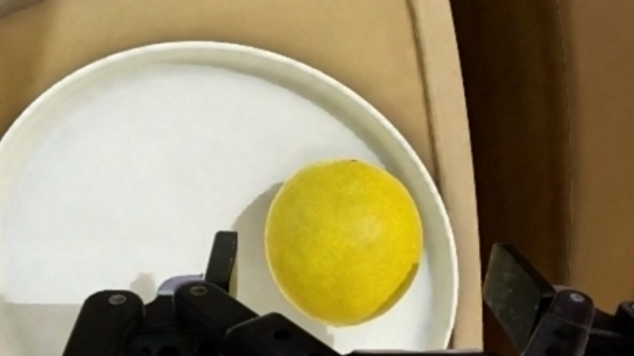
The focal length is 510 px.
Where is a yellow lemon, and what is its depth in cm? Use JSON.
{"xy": [341, 258], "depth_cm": 18.6}
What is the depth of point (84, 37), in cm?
22.7
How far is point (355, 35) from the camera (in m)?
0.224
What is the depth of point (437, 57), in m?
0.222
